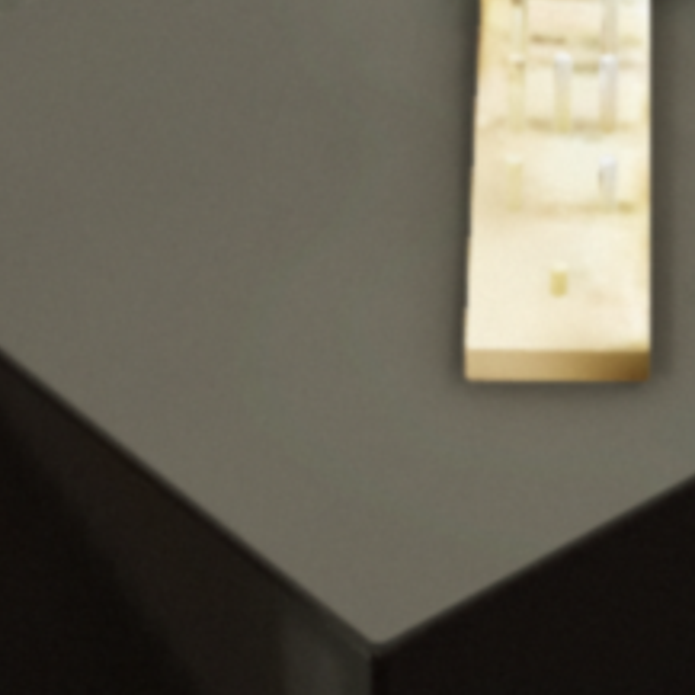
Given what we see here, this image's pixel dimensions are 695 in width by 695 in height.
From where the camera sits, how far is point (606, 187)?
151.9 centimetres

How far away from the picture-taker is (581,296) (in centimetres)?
149.4

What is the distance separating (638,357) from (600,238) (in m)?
0.054

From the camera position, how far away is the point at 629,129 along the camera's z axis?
1558 mm

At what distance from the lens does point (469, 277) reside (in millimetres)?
1502

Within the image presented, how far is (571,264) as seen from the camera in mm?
1506

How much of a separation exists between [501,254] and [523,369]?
0.151 ft

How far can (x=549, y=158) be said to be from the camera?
1.547 m

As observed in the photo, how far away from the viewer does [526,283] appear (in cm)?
149.9

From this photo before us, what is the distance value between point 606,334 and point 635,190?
0.070 metres

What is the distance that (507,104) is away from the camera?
1569 millimetres

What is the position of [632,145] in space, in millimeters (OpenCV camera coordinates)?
(87, -62, 1551)

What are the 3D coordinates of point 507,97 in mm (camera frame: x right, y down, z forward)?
(50, -77, 1572)

